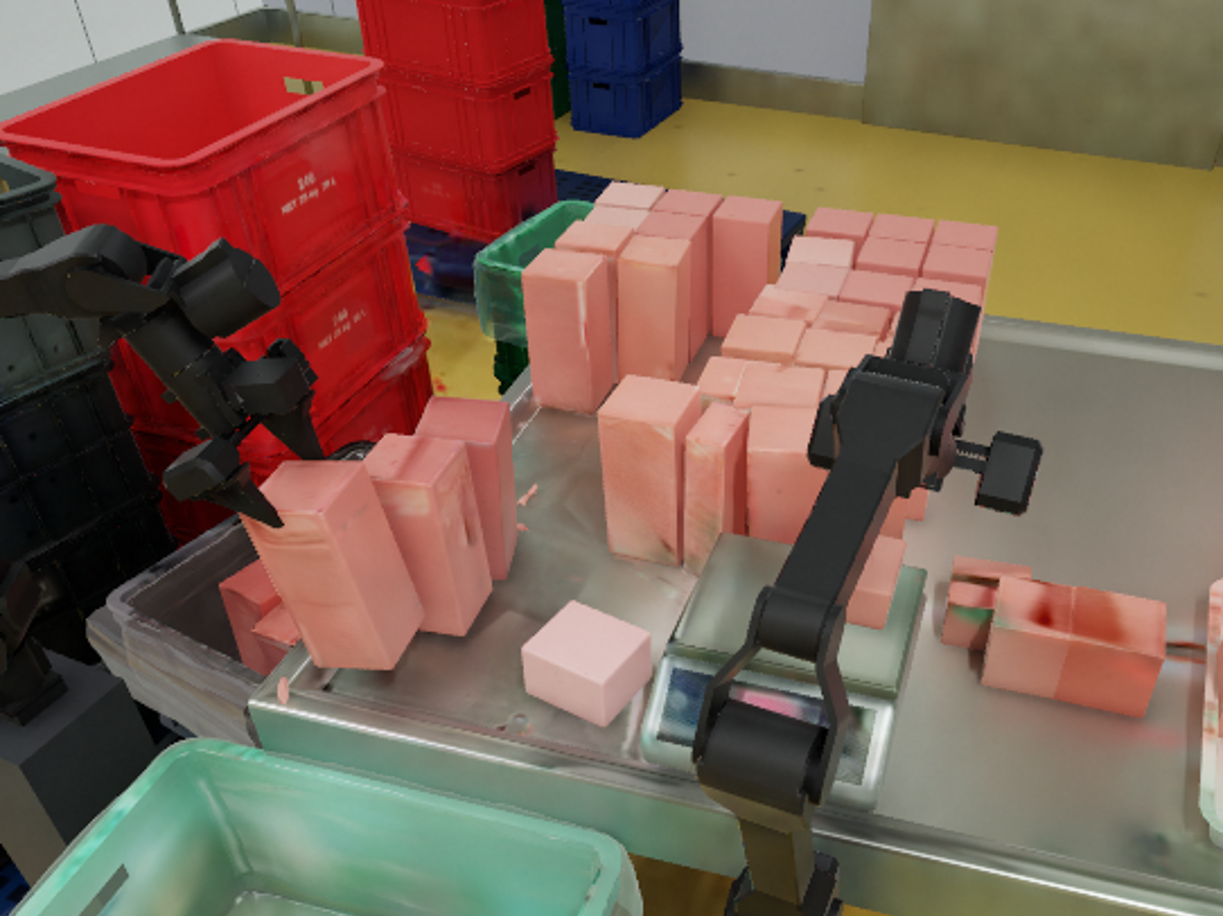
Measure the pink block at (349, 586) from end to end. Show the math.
Actual size ~ 22.9 cm
Edges: (287, 460), (391, 669)
Size in the image = sqrt((391 - 287)**2 + (669 - 460)**2) = 233 px
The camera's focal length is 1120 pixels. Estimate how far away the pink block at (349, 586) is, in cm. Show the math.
Distance from the camera = focal length * actual size / size in the image = 1120 * 22.9 / 233 = 110.1 cm
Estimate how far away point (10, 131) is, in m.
1.628
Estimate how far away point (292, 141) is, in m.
1.701
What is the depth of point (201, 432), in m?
1.014
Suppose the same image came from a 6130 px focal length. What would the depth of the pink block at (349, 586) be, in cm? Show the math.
Distance from the camera = focal length * actual size / size in the image = 6130 * 22.9 / 233 = 602.5 cm
